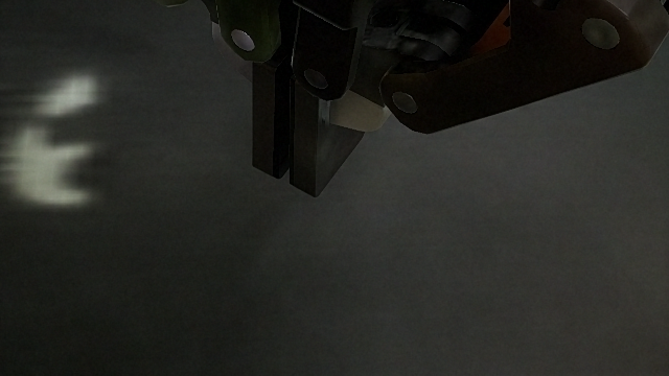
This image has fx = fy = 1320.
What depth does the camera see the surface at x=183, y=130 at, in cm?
31.7 cm

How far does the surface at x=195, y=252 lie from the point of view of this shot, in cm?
29.7 cm

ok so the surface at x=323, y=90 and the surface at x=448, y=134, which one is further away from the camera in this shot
the surface at x=448, y=134

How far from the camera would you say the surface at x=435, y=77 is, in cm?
22.3 cm

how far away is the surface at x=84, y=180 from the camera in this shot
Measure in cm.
30.7 cm

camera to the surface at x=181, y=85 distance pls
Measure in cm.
32.5 cm

